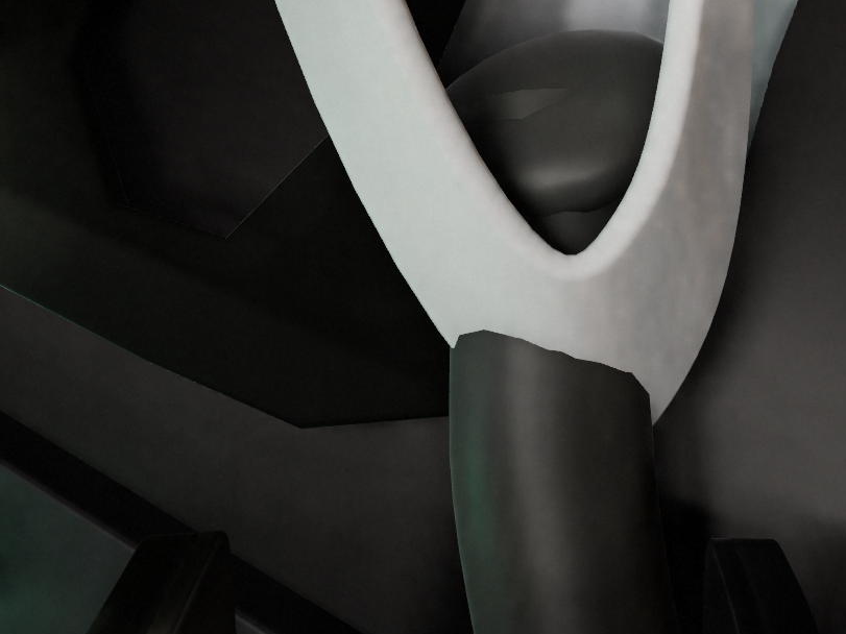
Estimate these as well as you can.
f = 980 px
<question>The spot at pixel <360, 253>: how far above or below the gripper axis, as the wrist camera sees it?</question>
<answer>up 2.0 cm</answer>
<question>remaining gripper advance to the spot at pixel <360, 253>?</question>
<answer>5.1 cm</answer>
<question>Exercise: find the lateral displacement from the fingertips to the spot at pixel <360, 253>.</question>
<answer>left 1.8 cm</answer>
